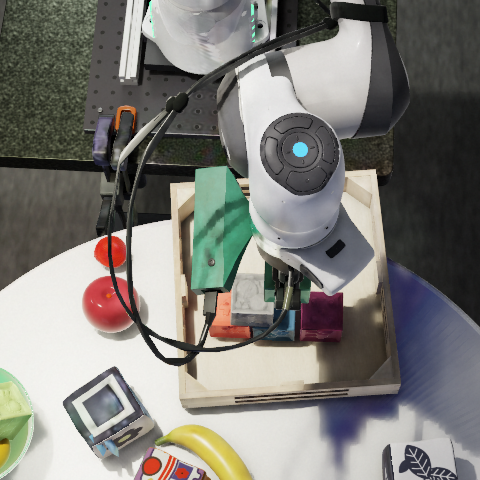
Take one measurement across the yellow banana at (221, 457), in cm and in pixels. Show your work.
True span ~ 11.2 cm
Edge pixels: (171, 431), (249, 472)
Span in the image = sqrt((249 - 171)**2 + (472 - 431)**2) = 88 px
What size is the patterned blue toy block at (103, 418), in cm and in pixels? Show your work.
True span ~ 8.1 cm
Edge pixels: (80, 434), (136, 396)
Span in the image = sqrt((136 - 80)**2 + (434 - 396)**2) = 68 px
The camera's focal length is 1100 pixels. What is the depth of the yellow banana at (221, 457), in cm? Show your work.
Depth = focal length * true span / span in the image = 1100 * 11.2 / 88 = 140.0 cm
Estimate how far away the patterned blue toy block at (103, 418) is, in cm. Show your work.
Depth = focal length * true span / span in the image = 1100 * 8.1 / 68 = 131.0 cm
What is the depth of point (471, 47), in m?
2.852
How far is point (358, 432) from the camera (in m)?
1.409
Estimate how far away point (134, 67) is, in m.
1.607
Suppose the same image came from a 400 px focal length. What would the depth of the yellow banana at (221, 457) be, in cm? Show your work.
Depth = focal length * true span / span in the image = 400 * 11.2 / 88 = 50.9 cm
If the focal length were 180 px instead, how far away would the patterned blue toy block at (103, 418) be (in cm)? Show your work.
Depth = focal length * true span / span in the image = 180 * 8.1 / 68 = 21.4 cm
